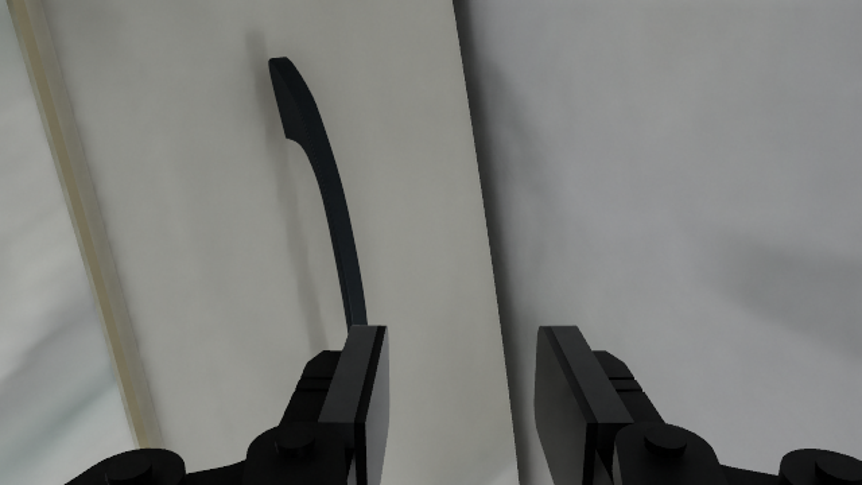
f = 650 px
What is the vertical displacement of the surface at 470,8 from the gripper axis in the gripper frame? Measure in mm.
Answer: Up: 79 mm
With depth held fixed, what translation aligns the gripper with the surface at 657,216? Measure in mm.
Answer: Right: 72 mm, then up: 7 mm
If I wanted my jaws lined up with the surface at 470,8, how far would I slide sideways? Measure in mm.
Answer: Right: 10 mm
Under 200 mm from my fingertips to the surface at 205,338? Return a boolean.
Answer: True
Along the approach direction, how far is the surface at 470,8 past the fingertips? Measure in mm.
Answer: 172 mm
Along the gripper's forward direction, how far do the fingertips have left to the surface at 657,216? Measure in mm.
Answer: 108 mm
